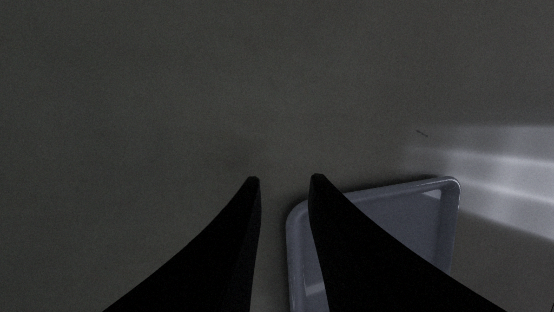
(1) Left of the end effector or right of it, where's the spot at (457, 197)?
Solution: right
(2) With respect to the gripper, is the spot at (314, 305) located on the left or on the right?
Solution: right
(3) Report the horizontal and vertical correction that brings the gripper in line with the spot at (321, 289). Roughly is fine. Say it as you would aloud.
Solution: five centimetres right and twenty centimetres down
(4) How much reach is still needed along the approach axis to get level with the spot at (457, 197)? Roughly is fine. Say it as you would aloud.
Solution: twelve centimetres
(5) How deep is the spot at (314, 305) relative to the fingertips, in the gripper's pointing direction? Roughly is fine. Say it as you would aloud.
Solution: four centimetres
